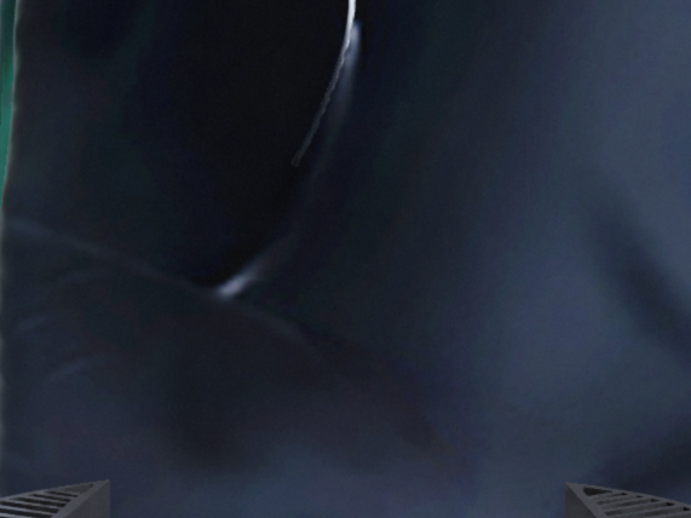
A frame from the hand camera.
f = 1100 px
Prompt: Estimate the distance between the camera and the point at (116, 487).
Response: 233 mm

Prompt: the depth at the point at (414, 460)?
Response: 213 mm

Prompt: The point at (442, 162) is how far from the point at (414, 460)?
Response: 58 mm

